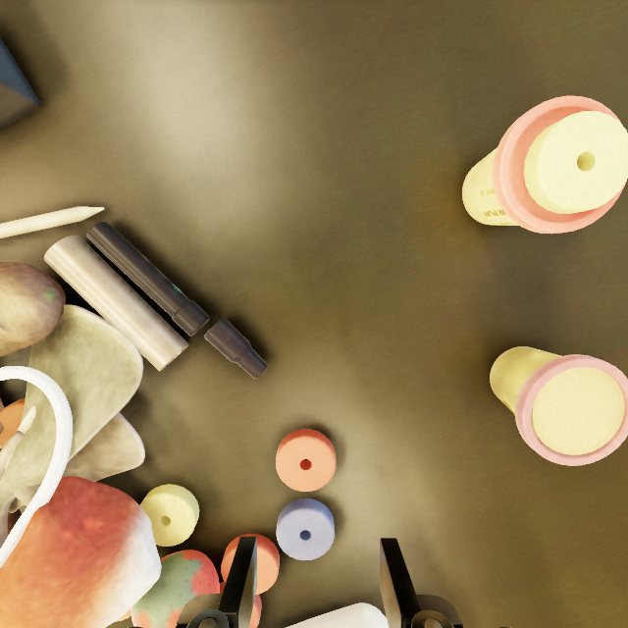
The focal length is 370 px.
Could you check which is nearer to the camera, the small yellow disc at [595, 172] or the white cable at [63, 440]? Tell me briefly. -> The small yellow disc, by the look of it.
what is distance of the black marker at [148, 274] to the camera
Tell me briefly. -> The camera is 204 mm from the black marker at [148, 274].
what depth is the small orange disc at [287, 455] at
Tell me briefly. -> 224 mm or so.
